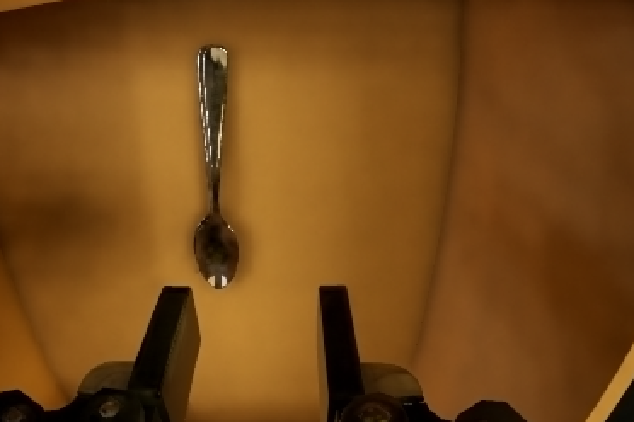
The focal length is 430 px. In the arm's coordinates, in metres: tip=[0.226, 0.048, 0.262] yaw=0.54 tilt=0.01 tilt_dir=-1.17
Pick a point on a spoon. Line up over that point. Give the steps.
Spoon: pixel (212, 233)
Going straight down, the gripper lands at: (274, 129)
Offset right in the image ≈ -0.044 m
Offset up in the image ≈ -0.071 m
Image right, in the arm's axes = (cos(yaw), sin(yaw)) = (cos(0.54), sin(0.54)) = (0.858, 0.514)
Image up, in the arm's axes = (-sin(yaw), cos(yaw)) = (-0.514, 0.858)
Move = offset right × image right + offset up × image up = -0.044 × (0.858, 0.514) + (-0.071) × (-0.514, 0.858) = (-0.001, -0.084) m
Target = tip + move = (0.226, 0.048) + (-0.001, -0.084) = (0.225, -0.036) m
Distance to move = √((-0.001)² + (-0.084)²) = 0.084 m
Lined up to begin with (within 0.02 m)? 0.084 ≥ 0.02, so no
